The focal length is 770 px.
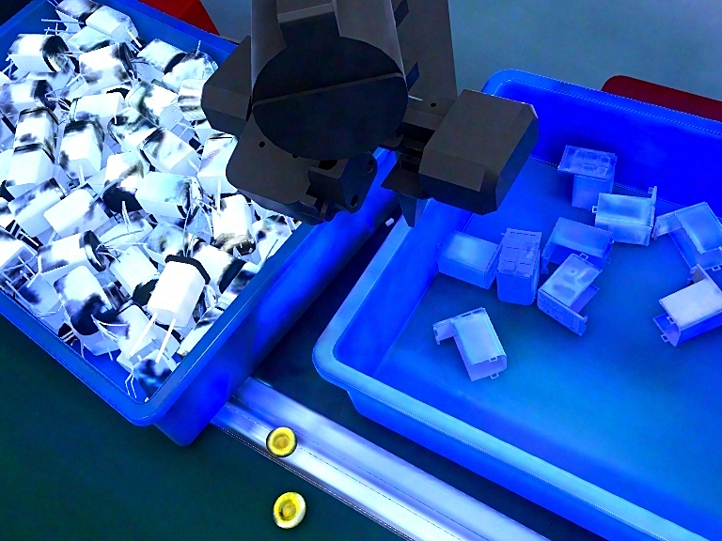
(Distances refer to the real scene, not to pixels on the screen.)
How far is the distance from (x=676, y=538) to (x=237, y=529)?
10.91 inches

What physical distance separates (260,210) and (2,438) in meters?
0.26

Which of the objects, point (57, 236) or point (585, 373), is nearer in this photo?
point (585, 373)

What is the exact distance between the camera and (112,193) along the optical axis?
591mm

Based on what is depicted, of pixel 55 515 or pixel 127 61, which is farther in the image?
pixel 127 61

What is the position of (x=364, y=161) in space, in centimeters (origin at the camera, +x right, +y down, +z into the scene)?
(0.2, -5.0, 35.1)

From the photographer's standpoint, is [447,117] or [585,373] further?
[585,373]

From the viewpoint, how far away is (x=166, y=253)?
581 mm

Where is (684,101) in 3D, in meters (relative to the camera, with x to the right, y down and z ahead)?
(0.424, -0.221, 1.004)

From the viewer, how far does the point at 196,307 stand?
1.800 feet

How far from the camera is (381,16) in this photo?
0.28 meters

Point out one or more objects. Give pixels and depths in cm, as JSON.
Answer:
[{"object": "plastic housing", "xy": [522, 285], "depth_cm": 53.4}, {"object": "housing tray", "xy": [705, 235], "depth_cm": 53.1}, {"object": "white electrical component", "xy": [29, 129], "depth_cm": 64.8}]

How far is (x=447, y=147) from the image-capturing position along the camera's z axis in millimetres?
371

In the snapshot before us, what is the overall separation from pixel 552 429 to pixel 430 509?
3.78 inches

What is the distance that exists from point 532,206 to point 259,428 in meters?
0.27

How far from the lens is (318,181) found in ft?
1.14

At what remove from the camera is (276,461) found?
53.0cm

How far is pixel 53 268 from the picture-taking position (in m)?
0.56
